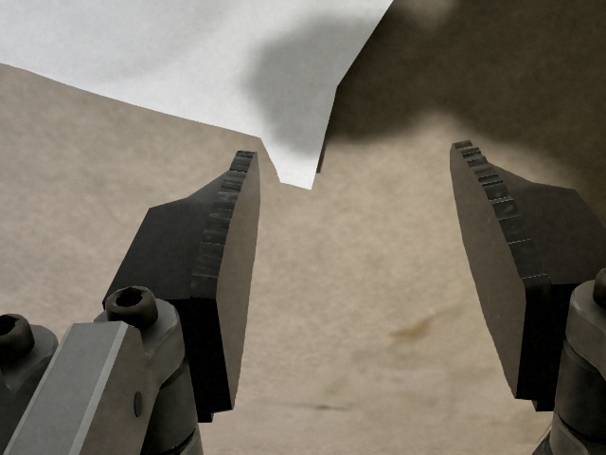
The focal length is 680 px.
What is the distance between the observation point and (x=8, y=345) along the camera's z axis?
0.071m

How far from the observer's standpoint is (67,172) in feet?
0.645

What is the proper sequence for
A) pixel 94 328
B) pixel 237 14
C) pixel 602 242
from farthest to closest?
pixel 237 14 > pixel 602 242 > pixel 94 328

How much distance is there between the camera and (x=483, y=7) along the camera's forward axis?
162 millimetres

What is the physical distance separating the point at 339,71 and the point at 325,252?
7.3cm

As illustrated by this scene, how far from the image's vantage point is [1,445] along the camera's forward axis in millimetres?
65

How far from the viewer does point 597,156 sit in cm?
19.3

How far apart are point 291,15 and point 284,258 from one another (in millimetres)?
98

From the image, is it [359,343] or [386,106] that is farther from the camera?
[359,343]

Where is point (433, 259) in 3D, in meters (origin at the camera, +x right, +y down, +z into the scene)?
(0.043, 0.010, 0.223)

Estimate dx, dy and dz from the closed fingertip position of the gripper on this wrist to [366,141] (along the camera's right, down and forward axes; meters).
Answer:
(0.008, -0.012, 0.050)

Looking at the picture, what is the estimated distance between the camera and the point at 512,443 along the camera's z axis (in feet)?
1.010

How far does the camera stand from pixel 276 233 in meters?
0.214

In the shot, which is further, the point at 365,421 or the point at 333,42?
the point at 365,421

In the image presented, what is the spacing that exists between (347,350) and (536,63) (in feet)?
0.425

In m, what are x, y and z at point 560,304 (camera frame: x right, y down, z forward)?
(0.031, 0.009, 0.082)

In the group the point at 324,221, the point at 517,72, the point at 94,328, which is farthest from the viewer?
the point at 324,221

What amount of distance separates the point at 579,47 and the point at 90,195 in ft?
0.461

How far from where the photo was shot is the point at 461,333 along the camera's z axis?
9.87 inches

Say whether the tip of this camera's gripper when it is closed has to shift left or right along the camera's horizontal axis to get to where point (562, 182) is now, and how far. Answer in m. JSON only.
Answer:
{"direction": "right", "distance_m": 0.066}

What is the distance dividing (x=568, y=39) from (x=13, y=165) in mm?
153

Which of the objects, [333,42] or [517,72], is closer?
[333,42]

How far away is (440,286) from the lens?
9.15 inches

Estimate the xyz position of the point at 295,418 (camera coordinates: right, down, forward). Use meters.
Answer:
(-0.003, 0.081, 0.291)

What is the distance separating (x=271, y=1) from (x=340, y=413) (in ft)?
0.654

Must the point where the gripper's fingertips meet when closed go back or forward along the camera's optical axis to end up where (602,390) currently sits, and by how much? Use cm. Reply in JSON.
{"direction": "back", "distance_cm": 6.4}

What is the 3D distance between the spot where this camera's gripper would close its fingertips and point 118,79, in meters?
0.050
